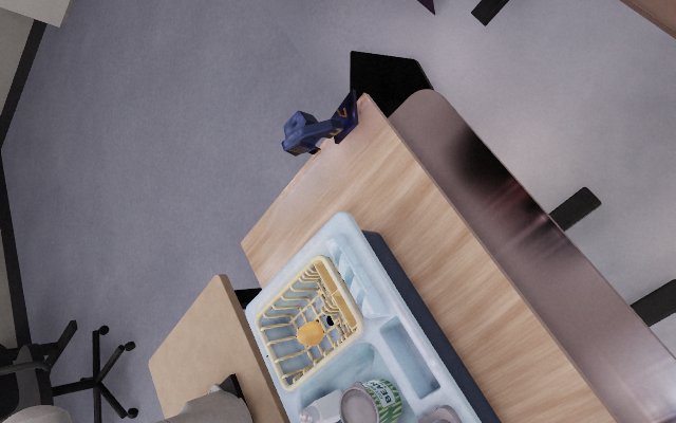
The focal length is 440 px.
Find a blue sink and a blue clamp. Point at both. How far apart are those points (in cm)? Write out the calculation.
Blue sink: pixel (377, 284), depth ≈ 56.2 cm
Blue clamp: pixel (300, 125), depth ≈ 69.2 cm
Gap in the image plane ≈ 25.5 cm
Depth gap = 69.2 - 56.2 = 13.0 cm
Straight-line distance = √(gap in the image plane² + depth gap²) = √(25.5² + 13.0²) = 28.6 cm
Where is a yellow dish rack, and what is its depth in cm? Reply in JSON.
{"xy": [338, 284], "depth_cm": 59.3}
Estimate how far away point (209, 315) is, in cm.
96.7
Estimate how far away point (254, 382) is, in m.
0.858
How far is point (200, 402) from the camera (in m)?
0.844
